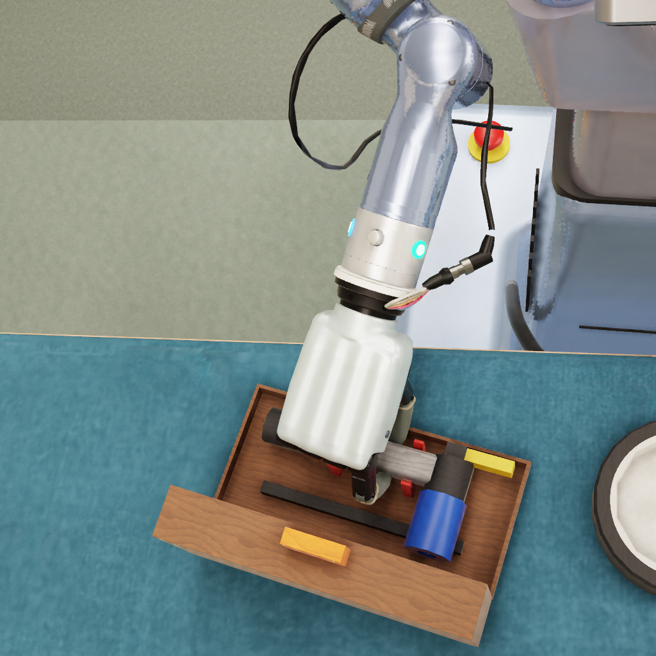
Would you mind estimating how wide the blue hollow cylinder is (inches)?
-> 1.5 in
